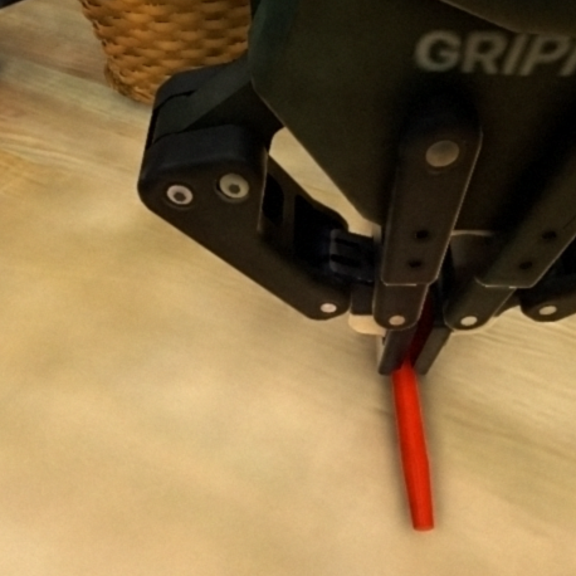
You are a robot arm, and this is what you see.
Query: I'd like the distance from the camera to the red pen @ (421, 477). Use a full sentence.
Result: By my estimate, the red pen @ (421, 477) is 12.9 cm from the camera.
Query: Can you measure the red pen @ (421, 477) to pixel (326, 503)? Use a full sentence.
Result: The Euclidean distance from the red pen @ (421, 477) to pixel (326, 503) measures 2.9 cm.
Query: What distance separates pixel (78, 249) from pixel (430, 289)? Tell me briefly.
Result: The straight-line distance between pixel (78, 249) and pixel (430, 289) is 15.2 cm.
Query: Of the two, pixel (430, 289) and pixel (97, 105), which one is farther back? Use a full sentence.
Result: Of pixel (430, 289) and pixel (97, 105), the camera is farther from pixel (97, 105).
